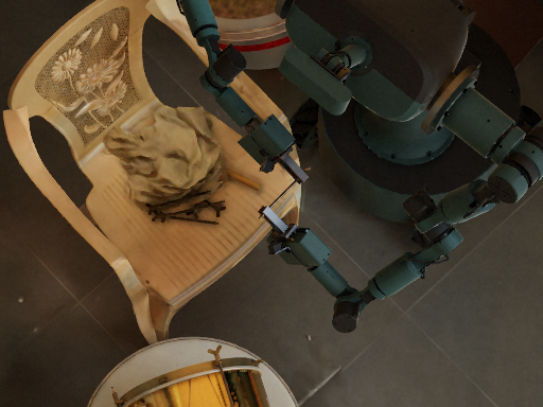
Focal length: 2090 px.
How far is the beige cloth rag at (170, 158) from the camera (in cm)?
481.8
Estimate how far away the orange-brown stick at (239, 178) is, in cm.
498.4
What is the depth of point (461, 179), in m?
4.979
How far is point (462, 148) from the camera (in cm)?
500.3
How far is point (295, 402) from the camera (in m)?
4.586
